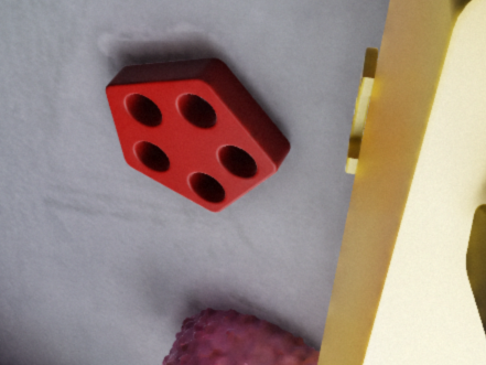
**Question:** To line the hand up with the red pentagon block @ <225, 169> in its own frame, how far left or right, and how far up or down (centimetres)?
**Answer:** 1.2 cm to the right / 7.3 cm down

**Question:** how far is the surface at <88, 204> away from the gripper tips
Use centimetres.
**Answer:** Roughly 22.4 cm

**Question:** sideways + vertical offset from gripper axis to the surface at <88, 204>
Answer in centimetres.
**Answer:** 3.4 cm to the left / 12.3 cm down

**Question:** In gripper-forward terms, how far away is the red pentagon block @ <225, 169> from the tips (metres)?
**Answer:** Roughly 0.130 m

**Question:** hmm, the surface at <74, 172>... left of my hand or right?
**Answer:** Left

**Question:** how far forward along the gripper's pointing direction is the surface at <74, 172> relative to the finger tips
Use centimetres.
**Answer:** Roughly 18.2 cm

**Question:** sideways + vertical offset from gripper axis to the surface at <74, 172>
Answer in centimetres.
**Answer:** 3.8 cm to the left / 10.8 cm down

